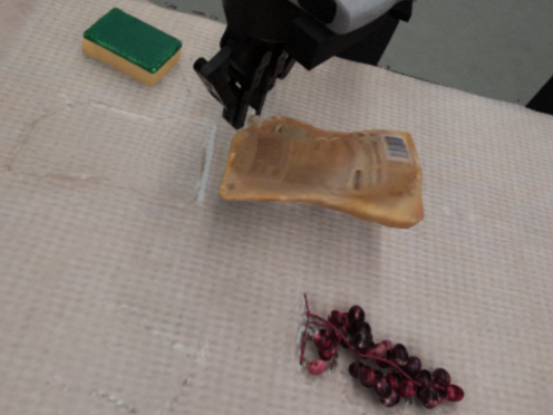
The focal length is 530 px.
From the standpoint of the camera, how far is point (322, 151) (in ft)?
1.65

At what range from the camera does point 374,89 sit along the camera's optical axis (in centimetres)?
74.8

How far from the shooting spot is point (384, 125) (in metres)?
0.71

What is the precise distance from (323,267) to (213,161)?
17.6 cm

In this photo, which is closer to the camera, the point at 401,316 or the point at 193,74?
the point at 401,316

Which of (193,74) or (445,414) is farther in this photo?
(193,74)

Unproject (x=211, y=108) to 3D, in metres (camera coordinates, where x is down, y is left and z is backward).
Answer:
(-0.122, 0.080, -0.655)

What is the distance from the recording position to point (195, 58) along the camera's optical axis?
69.5 cm

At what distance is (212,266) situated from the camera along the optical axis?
0.54 metres

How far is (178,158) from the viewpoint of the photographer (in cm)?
60.2

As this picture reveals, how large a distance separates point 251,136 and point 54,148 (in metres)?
0.22

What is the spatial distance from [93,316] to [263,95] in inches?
10.16

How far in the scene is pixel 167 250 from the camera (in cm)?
53.8

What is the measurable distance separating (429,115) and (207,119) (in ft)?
1.05

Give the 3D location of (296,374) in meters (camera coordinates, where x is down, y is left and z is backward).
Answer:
(0.158, -0.019, -0.500)

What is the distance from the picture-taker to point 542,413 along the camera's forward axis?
1.767 ft
